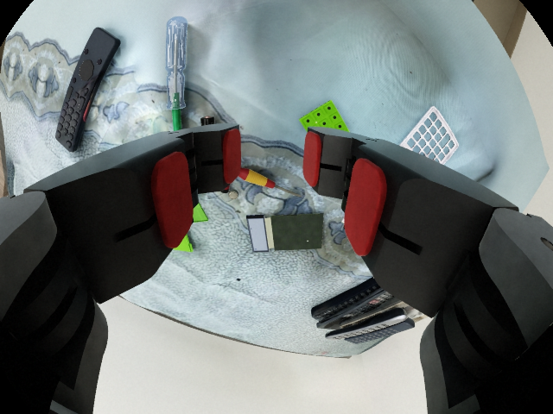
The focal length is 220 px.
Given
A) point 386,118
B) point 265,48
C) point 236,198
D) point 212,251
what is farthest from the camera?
point 212,251

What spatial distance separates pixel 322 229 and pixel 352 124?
133 mm

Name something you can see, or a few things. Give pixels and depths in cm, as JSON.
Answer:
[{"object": "dark green circuit board", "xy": [267, 229], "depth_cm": 27.5}, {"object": "black remote", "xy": [98, 53], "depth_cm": 13.9}, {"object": "clear blue green screwdriver", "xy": [174, 49], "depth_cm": 14.8}, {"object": "dark remote", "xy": [375, 320], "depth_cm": 30.4}]

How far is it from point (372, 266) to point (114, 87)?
0.288 meters

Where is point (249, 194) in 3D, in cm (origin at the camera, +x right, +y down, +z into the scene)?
(-3.1, -1.4, 25.2)

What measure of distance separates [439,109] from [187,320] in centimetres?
58.2

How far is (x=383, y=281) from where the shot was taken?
0.218ft

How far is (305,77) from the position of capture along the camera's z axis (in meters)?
0.184

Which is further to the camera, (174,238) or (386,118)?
(386,118)

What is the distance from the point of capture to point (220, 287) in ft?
1.134

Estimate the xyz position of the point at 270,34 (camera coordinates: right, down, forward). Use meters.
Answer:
(-0.006, -0.161, 0.160)

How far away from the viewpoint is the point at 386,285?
0.066 m

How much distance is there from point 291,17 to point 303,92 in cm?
7.8

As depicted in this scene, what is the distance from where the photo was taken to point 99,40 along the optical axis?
0.132m

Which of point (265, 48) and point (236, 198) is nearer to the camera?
point (265, 48)

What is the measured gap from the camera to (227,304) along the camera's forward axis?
374mm

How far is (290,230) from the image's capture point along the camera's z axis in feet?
0.900

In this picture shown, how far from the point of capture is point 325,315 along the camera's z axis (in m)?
0.354
